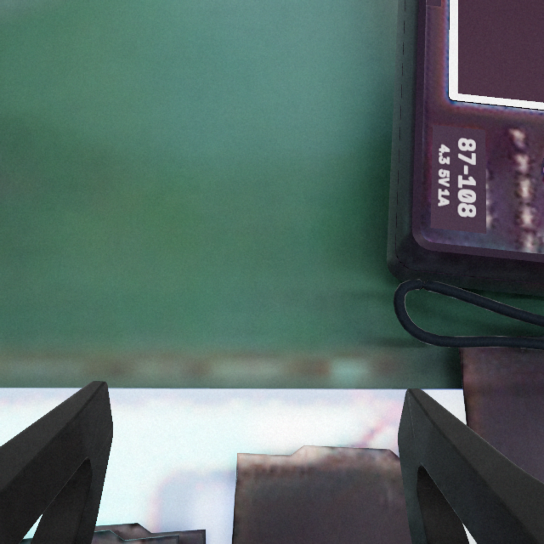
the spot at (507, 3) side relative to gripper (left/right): Right.
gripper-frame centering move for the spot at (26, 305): 7.8 cm to the left; 2.2 cm down.
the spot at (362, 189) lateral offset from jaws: 3.6 cm to the right.
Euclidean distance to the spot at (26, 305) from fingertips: 10.9 cm.
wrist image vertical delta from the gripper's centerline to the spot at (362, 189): 0.5 cm up.
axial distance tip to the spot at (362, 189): 10.7 cm.
